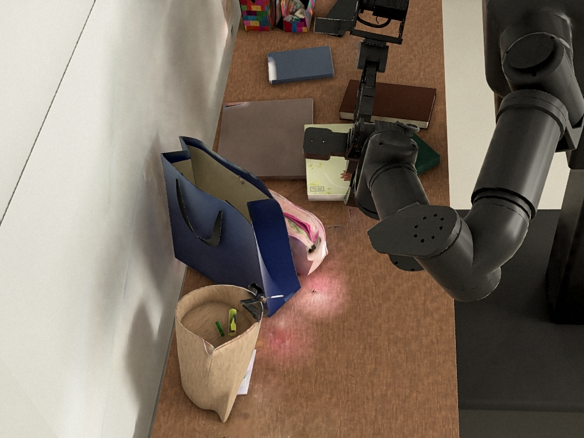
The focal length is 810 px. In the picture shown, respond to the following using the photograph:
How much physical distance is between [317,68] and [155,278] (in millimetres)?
688

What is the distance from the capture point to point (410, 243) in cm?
101.1

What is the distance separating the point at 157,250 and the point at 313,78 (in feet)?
2.043

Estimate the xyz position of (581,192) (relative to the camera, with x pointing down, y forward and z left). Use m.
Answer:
(-0.052, 1.588, -0.566)

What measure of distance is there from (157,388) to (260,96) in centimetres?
71.9

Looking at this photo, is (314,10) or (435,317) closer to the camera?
(435,317)

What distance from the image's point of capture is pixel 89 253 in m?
1.155

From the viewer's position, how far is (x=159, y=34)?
1479 millimetres

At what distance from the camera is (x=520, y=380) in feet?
5.902

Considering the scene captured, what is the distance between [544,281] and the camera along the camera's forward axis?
196.2 cm

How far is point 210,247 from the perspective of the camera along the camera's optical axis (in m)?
1.435

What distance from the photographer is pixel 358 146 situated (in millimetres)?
1314

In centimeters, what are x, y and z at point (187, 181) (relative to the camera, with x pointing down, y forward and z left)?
(-6.2, 134.9, 17.4)

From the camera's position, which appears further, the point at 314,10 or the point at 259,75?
the point at 314,10

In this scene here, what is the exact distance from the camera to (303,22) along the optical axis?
6.472 feet

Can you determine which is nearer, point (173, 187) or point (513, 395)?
point (173, 187)

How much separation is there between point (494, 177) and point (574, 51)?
1.065ft

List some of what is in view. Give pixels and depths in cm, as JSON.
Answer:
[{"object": "dark grey clip", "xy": [255, 312], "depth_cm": 131.6}, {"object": "blue-grey rectangular slab", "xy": [319, 66], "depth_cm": 188.2}]
